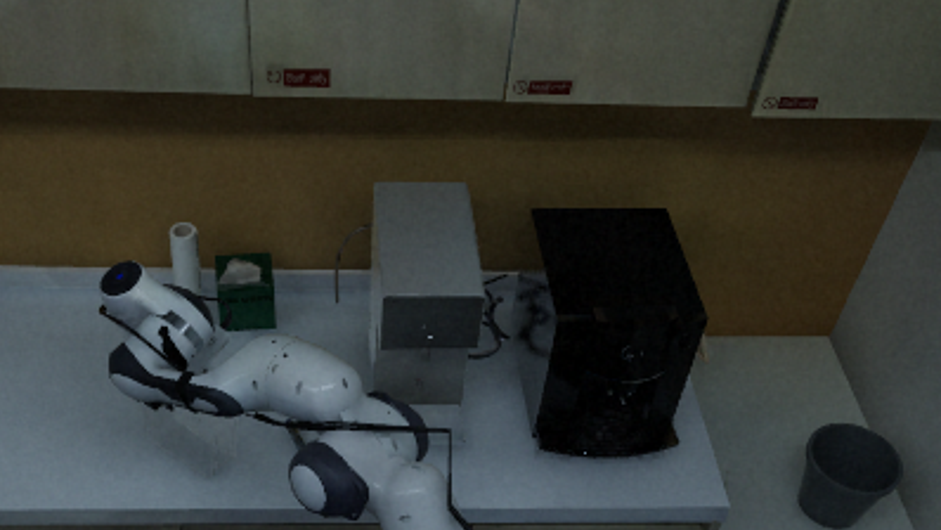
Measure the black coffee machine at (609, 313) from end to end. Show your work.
Actual size ≈ 49.0 cm
Opposite edges: (609, 208), (609, 456)
Size in pixels = 456 - 208 = 248 px
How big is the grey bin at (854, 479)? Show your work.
Actual size ≈ 21.4 cm
Opposite edges: (803, 511), (879, 435)
Size in pixels = √((879 - 803)² + (511 - 435)²) = 107 px
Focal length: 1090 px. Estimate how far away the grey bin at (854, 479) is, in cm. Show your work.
Depth = focal length · actual size / size in pixels = 1090 · 21.4 / 107 = 218.0 cm
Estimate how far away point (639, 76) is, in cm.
173.6
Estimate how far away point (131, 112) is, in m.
2.092
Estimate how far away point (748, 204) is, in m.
2.339
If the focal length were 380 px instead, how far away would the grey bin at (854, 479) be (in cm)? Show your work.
Depth = focal length · actual size / size in pixels = 380 · 21.4 / 107 = 76.0 cm
